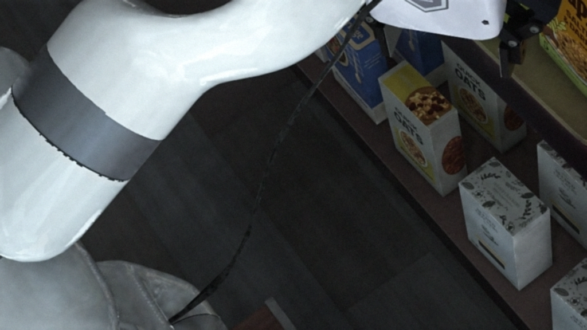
1. Which is farther away in this picture, the spot at pixel (422, 106) or the spot at pixel (260, 136)? Answer in a sentence.
Out of the spot at pixel (422, 106) and the spot at pixel (260, 136), the one further from the camera is the spot at pixel (260, 136).
2. Which of the white box seen at (434, 150) or the spot at pixel (490, 69) is the shorter distance from the camera? Answer in a sentence.
Between the white box seen at (434, 150) and the spot at pixel (490, 69), the one closer to the camera is the spot at pixel (490, 69).
3. Is the spot at pixel (175, 12) out past 5 m from the camera? (Y/N)
N
4. Please compute the straight-line distance between the white box seen at (434, 150) and the spot at pixel (228, 181). [m] Answer in a sentence.
The Euclidean distance from the white box seen at (434, 150) to the spot at pixel (228, 181) measures 0.47 m.
5. distance the spot at pixel (422, 106) and the spot at pixel (190, 152)
[m] Answer in a sentence.
Between the spot at pixel (422, 106) and the spot at pixel (190, 152), the distance is 0.57 m.
